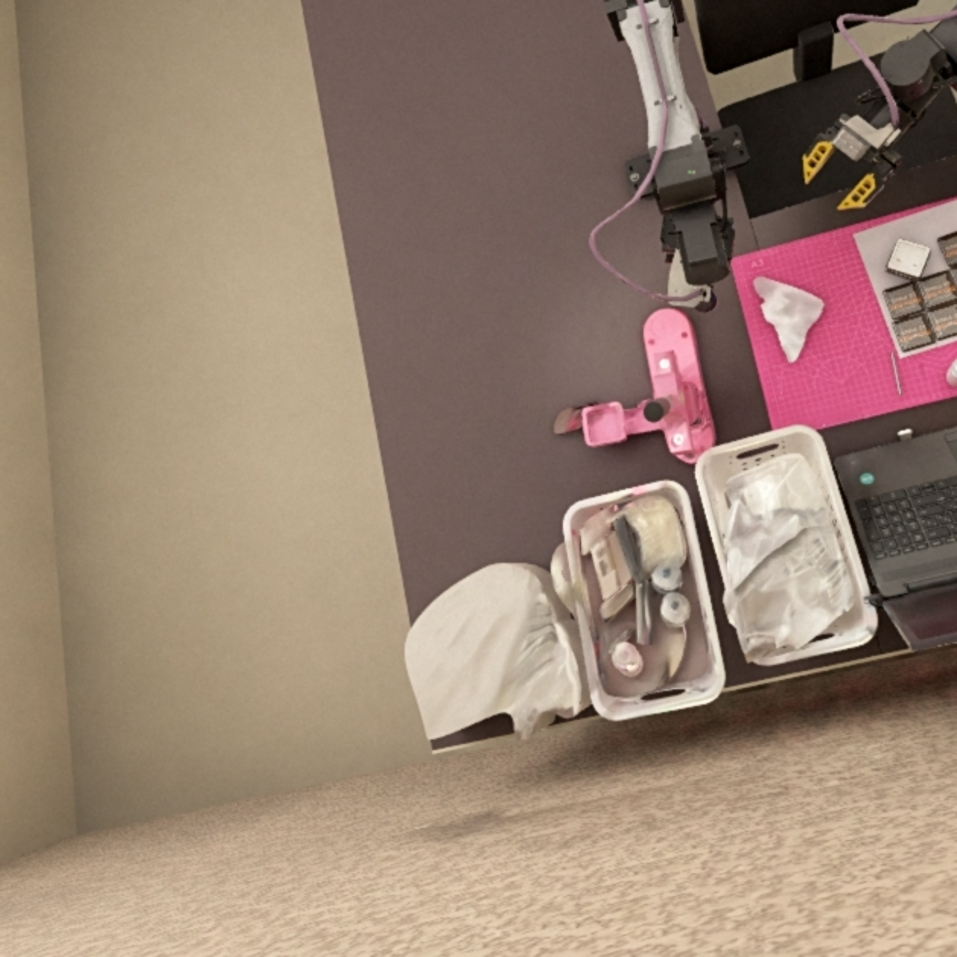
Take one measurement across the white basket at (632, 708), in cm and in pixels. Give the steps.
Real size: about 30.5 cm
Edges: (619, 491), (663, 711)
Size in the image = sqrt((663 - 619)^2 + (711 - 491)^2) = 224 px
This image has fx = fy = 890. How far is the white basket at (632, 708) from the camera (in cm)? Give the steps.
Distance = focal length * real size / size in the image = 890 * 30.5 / 224 = 121.2 cm
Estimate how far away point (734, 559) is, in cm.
122.6
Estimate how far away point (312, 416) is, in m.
2.423
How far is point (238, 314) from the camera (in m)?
2.549
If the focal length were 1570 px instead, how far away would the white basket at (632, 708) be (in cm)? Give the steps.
Distance = focal length * real size / size in the image = 1570 * 30.5 / 224 = 213.8 cm
